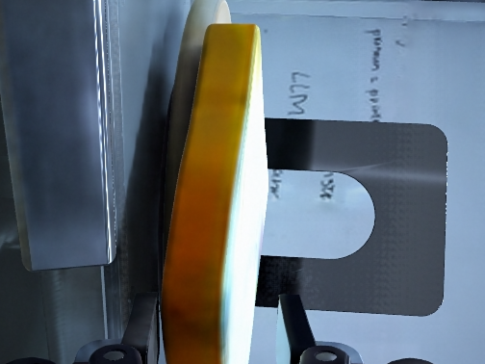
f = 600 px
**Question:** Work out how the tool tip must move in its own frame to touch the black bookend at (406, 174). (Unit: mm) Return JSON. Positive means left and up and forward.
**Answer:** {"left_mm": -120, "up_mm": 8, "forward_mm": 189}

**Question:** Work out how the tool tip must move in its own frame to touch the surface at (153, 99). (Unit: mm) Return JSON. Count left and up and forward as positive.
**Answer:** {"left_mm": 25, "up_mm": 64, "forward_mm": 70}

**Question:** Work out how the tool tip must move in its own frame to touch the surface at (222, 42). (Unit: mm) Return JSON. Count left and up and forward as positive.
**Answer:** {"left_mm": -2, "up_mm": 86, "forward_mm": 55}

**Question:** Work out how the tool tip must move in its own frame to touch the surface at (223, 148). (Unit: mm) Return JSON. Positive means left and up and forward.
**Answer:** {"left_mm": -2, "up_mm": 52, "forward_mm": 22}

